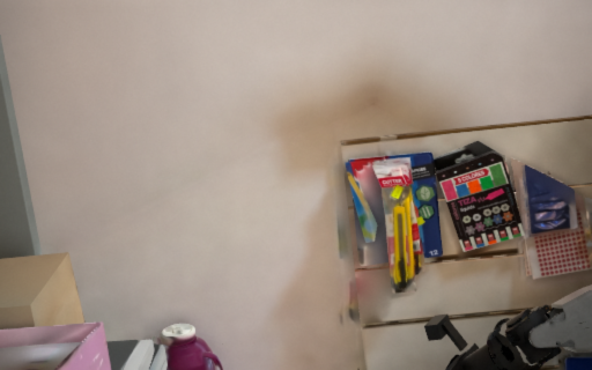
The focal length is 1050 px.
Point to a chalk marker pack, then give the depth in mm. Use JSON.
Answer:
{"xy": [473, 195], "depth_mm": 1611}

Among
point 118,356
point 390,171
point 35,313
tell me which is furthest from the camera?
point 390,171

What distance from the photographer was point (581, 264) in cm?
163.2

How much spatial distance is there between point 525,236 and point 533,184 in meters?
0.09

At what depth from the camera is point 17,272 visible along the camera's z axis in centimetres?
145.9

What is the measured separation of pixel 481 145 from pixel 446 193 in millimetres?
92

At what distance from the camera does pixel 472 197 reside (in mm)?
1612

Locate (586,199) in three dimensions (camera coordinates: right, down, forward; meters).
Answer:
(0.443, 0.022, 1.599)

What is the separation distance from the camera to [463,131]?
1617mm

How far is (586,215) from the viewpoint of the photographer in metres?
1.61

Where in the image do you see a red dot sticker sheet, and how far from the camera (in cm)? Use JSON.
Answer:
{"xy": [548, 246], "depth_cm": 163.7}

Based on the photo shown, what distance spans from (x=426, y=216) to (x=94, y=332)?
0.58 meters

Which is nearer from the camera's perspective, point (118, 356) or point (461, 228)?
point (118, 356)

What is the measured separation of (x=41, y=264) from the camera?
1.48 metres

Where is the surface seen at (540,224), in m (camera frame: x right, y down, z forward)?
(0.377, 0.062, 1.621)

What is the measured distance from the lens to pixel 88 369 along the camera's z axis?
4.163 ft

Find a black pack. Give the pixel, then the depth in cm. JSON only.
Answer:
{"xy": [473, 148], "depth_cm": 161.4}

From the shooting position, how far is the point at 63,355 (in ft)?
4.16

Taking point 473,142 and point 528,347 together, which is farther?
point 473,142

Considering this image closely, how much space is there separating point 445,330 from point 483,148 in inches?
11.17
